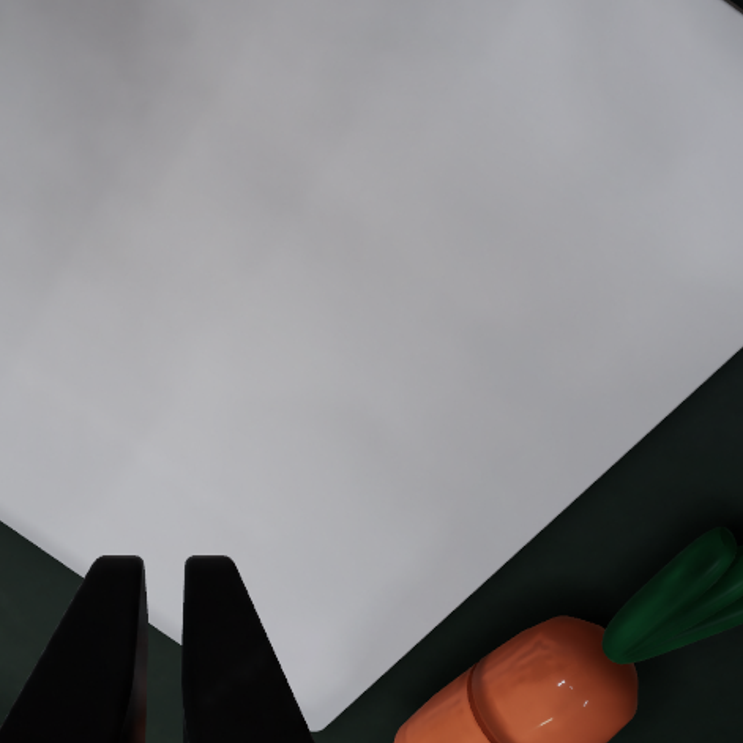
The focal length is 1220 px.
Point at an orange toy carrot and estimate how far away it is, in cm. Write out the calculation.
Location: (527, 737)
Endpoints: (555, 617), (626, 723)
Span in pixels = sqrt((626 - 555)**2 + (723 - 617)**2) = 128 px
Actual span ~ 3.7 cm
Depth = focal length * actual span / span in pixels = 1220 * 3.7 / 128 = 35.3 cm
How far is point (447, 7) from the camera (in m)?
0.30
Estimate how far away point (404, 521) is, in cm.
39.0
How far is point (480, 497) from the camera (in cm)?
37.6
